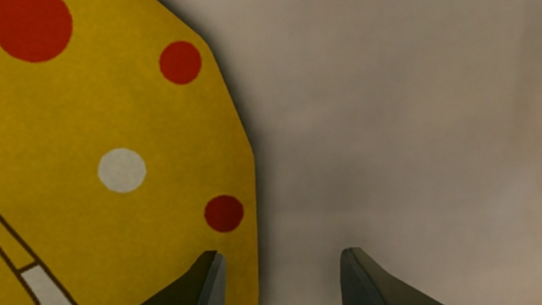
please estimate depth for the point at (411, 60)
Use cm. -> Roughly 21.6 centimeters.
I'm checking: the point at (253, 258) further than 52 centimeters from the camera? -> no
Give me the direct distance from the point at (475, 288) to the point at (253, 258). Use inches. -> That's roughly 3.3 inches.
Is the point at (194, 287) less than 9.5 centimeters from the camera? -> no
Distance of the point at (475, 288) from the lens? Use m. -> Depth: 0.242 meters.
